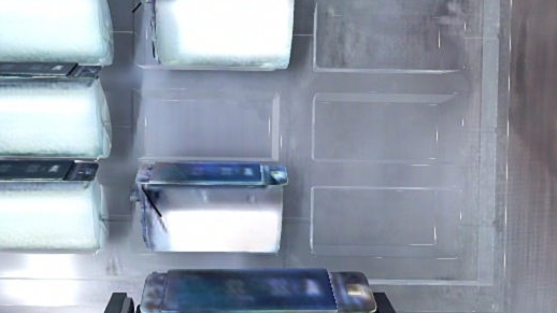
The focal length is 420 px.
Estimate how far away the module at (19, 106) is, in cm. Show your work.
Real size ~ 4.8 cm
Opposite edges: (18, 156), (20, 61)
Size in pixels = sqrt((20 - 18)**2 + (156 - 61)**2) = 95 px
Distance = focal length * real size / size in pixels = 420 * 4.8 / 95 = 21.2 cm
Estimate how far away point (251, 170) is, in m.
0.20
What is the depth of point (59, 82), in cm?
20.1
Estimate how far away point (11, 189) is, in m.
0.20
